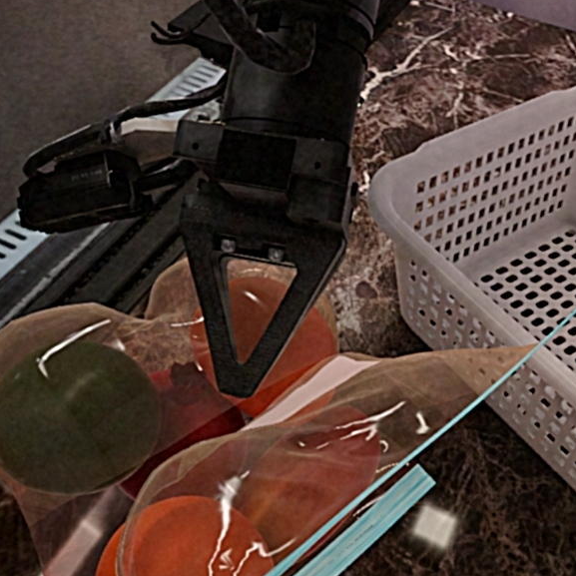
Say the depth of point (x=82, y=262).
487 millimeters.
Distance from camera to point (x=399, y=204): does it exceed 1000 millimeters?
Nope.
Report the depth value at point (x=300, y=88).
272 millimeters.
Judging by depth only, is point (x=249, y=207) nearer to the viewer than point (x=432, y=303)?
Yep.
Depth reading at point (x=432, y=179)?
594 millimeters.
